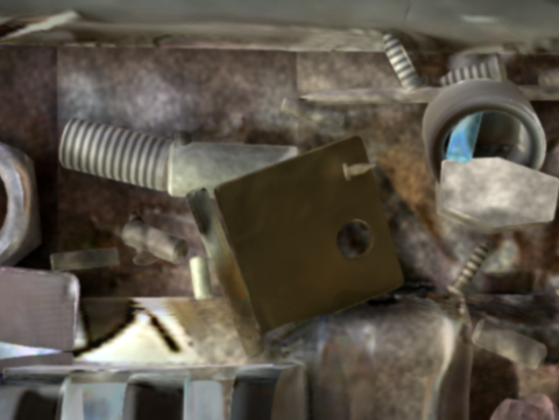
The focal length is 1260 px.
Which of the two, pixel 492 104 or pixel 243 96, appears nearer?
pixel 492 104

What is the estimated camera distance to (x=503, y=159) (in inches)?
11.66

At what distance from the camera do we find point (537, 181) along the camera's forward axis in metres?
0.295

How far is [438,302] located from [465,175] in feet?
0.101

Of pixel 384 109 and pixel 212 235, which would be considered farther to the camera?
pixel 384 109

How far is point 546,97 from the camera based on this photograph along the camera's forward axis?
0.303 m

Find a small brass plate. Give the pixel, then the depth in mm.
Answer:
(305, 282), 292 mm

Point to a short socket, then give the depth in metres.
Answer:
[493,102], 0.289 metres

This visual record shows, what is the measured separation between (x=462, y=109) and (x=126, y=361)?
97 millimetres

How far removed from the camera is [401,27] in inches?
12.07

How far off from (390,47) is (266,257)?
0.060 metres

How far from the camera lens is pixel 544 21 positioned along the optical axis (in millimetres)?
301

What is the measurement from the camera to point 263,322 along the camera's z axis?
290 millimetres

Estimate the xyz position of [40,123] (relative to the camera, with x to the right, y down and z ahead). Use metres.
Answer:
(-0.059, -0.022, 0.312)

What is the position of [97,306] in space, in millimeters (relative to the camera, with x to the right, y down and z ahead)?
(-44, 23, 301)

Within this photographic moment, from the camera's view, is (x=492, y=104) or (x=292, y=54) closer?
(x=492, y=104)

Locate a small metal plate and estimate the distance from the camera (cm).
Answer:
(32, 312), 29.0 cm

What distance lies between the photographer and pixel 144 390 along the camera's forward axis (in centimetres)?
24.3

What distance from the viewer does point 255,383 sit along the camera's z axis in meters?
0.244
